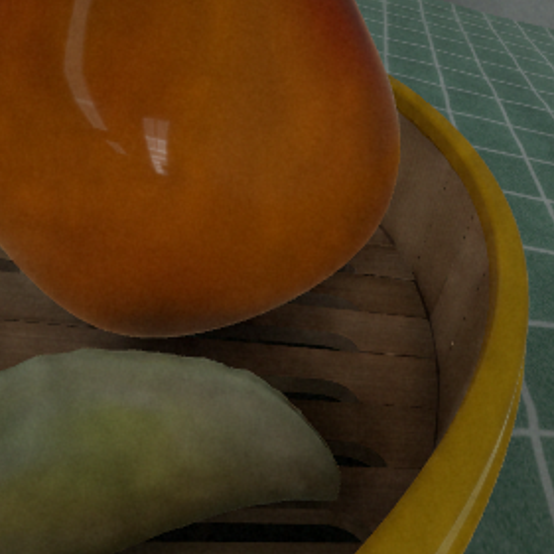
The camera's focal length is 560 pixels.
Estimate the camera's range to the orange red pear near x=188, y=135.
About 8.3 cm from the camera.

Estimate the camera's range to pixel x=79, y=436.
About 7.6 cm from the camera.

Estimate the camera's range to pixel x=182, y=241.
About 8.8 cm from the camera.

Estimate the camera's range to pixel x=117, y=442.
About 7.8 cm from the camera.

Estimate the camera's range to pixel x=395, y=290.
About 13.8 cm from the camera.

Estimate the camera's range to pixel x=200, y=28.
About 8.3 cm from the camera.

